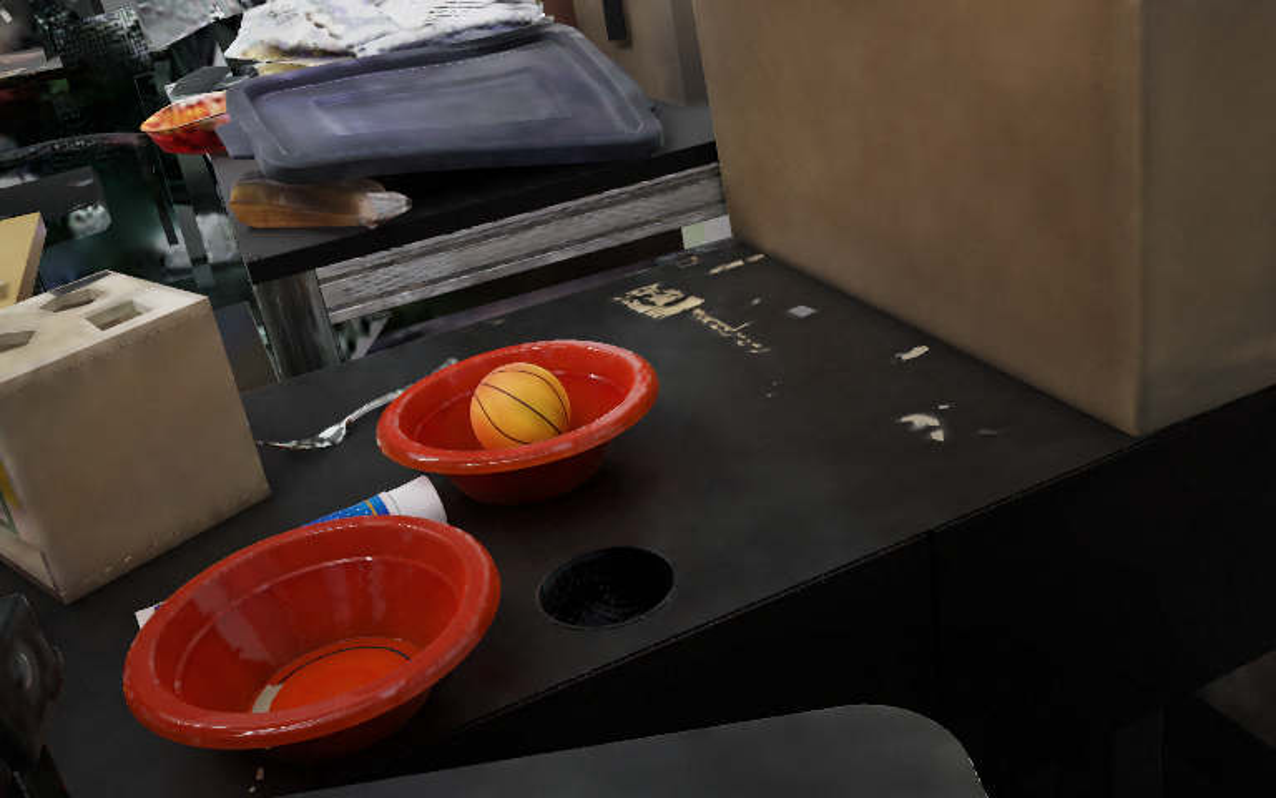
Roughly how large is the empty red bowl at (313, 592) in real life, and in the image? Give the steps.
True span ≈ 16.9 cm
Edge pixels: (127, 706), (499, 582)
Apparent span = √((499 − 127)² + (706 − 582)²) = 392 px
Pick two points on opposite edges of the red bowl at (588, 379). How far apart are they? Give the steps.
True span ≈ 16.4 cm
Edge pixels: (388, 457), (659, 389)
Apparent span = √((659 − 388)² + (457 − 389)²) = 279 px
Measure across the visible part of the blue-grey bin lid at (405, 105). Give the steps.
True span ≈ 37.3 cm
Edge pixels: (229, 119), (641, 87)
Apparent span = √((641 − 229)² + (119 − 87)²) = 413 px
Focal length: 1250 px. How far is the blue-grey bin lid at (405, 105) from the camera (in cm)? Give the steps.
Depth = focal length × true span ÷ apparent span = 1250 × 37.3 ÷ 413 = 112.9 cm
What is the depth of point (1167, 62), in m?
0.629
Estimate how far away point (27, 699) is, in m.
0.270
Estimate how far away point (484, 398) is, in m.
0.766
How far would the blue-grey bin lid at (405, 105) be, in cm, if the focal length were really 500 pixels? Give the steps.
Depth = focal length × true span ÷ apparent span = 500 × 37.3 ÷ 413 = 45.2 cm
